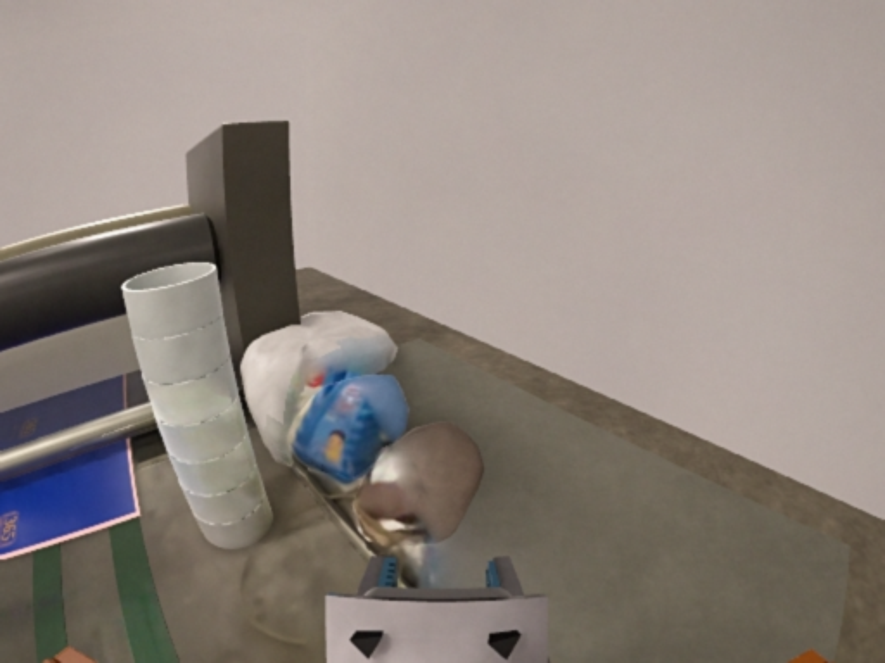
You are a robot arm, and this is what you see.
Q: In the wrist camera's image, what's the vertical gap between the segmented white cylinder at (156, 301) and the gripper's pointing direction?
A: up: 12.1 centimeters
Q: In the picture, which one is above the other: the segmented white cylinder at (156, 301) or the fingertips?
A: the segmented white cylinder at (156, 301)
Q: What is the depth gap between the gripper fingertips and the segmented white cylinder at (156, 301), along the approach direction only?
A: 18.1 centimeters
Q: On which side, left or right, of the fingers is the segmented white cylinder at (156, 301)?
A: left
